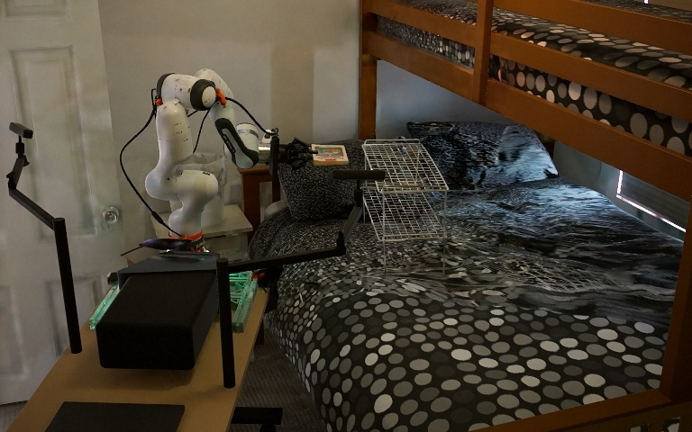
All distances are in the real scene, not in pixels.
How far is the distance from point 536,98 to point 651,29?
0.531 meters

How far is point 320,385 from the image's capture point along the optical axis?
8.634ft

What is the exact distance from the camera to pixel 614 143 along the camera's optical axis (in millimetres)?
2129

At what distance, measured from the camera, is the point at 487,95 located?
8.889 feet

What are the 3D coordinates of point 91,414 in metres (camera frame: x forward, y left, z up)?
(2.212, 0.685, -0.535)

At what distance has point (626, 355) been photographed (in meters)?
2.470

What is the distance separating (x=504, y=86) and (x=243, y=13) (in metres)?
1.412

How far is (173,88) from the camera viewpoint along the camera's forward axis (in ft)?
8.892

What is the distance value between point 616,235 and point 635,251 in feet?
0.495

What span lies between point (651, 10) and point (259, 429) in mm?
2219

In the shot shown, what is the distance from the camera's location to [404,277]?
295.0 cm

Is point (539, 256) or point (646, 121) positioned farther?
point (539, 256)

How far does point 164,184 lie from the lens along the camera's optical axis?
2797 millimetres

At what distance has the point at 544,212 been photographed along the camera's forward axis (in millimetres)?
3627

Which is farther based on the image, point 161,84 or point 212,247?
point 212,247

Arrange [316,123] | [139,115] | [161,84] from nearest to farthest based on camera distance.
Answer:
[161,84] < [139,115] < [316,123]

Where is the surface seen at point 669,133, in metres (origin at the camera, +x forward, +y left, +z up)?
(1.967, -0.775, 0.197)
